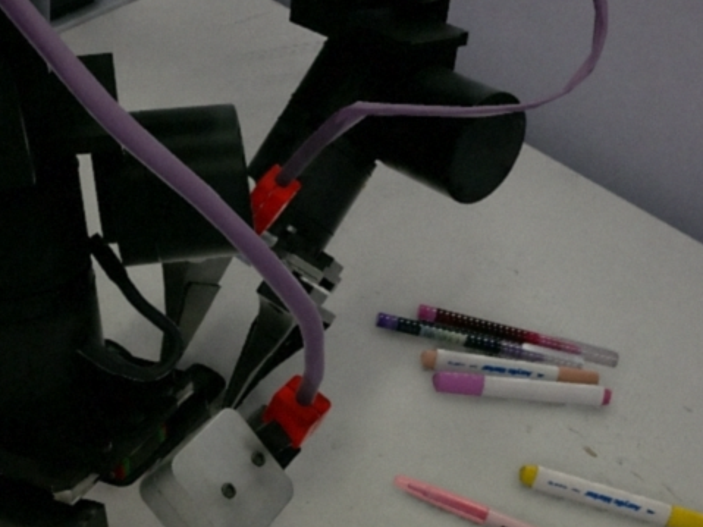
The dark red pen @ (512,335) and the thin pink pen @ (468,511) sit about 16.5 centimeters from each other.
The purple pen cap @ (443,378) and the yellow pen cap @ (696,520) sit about 17.0 centimeters from each other.
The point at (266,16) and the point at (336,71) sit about 45.9 centimeters from each other.
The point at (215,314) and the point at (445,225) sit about 22.6 centimeters from each other.
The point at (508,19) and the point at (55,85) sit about 66.8 centimeters from each other.
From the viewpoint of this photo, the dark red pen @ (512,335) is 76.6 centimeters away.
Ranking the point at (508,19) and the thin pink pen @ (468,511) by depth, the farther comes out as the point at (508,19).
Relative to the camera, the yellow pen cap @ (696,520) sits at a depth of 68.4 centimeters.
